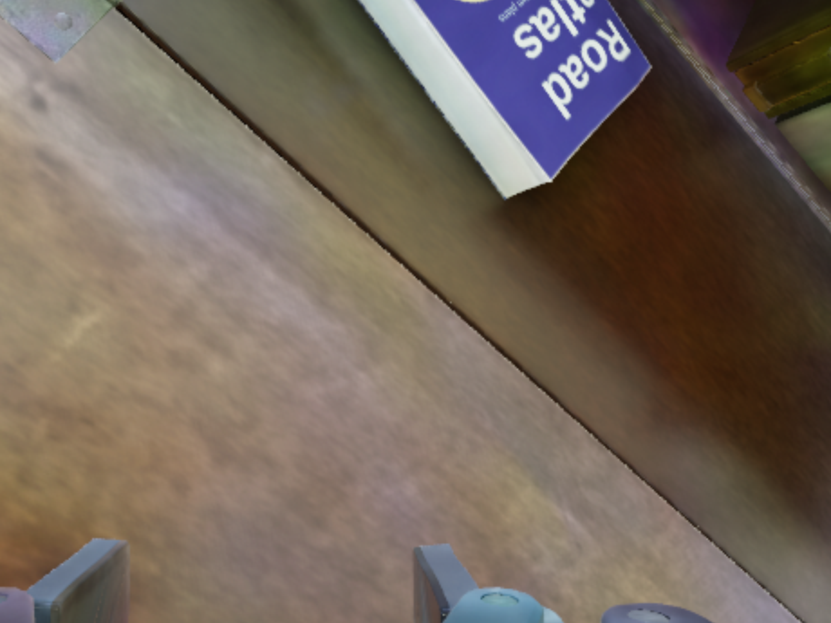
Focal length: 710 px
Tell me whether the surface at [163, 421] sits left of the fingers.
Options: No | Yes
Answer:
Yes
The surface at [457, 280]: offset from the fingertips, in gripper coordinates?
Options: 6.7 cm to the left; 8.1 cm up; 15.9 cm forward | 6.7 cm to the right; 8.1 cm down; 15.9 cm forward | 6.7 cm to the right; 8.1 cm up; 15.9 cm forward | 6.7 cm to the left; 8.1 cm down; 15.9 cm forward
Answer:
6.7 cm to the right; 8.1 cm up; 15.9 cm forward
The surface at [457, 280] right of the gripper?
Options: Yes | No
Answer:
Yes
